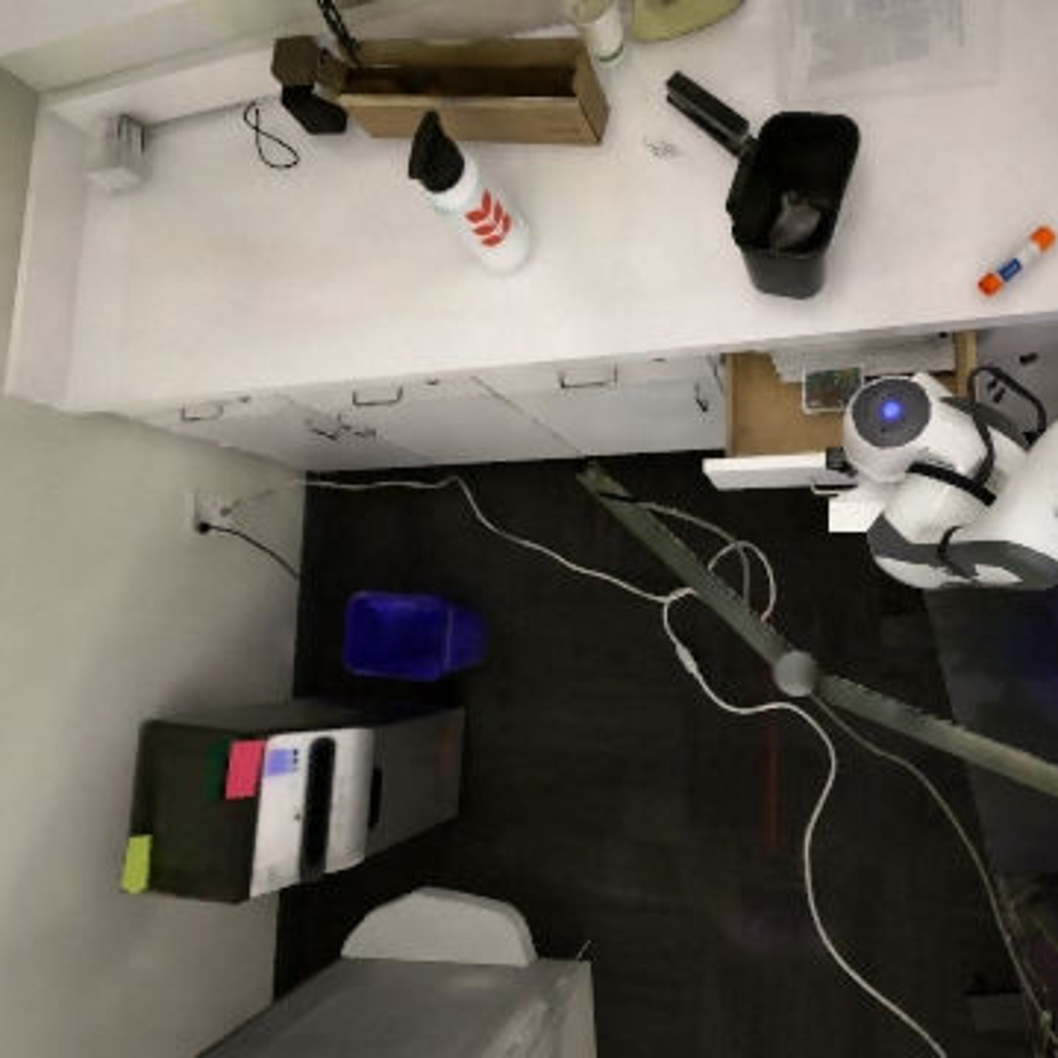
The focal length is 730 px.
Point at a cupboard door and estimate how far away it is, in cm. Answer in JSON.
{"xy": [524, 439], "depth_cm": 178.2}
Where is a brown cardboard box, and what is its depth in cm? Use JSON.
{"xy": [383, 104], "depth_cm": 121.0}
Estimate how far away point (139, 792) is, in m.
1.57
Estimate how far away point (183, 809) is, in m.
1.53
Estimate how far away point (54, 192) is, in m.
1.48
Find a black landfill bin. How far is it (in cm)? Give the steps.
Pixel: (792, 151)
Opposite edges: (729, 191), (845, 212)
Size in pixels = √((845 - 729)² + (212 - 191)²) = 118 px
Actual size ≈ 15.0 cm
Depth = focal length · actual size / size in pixels = 730 · 15.0 / 118 = 92.8 cm
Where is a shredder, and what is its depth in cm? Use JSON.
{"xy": [230, 821], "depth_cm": 150.0}
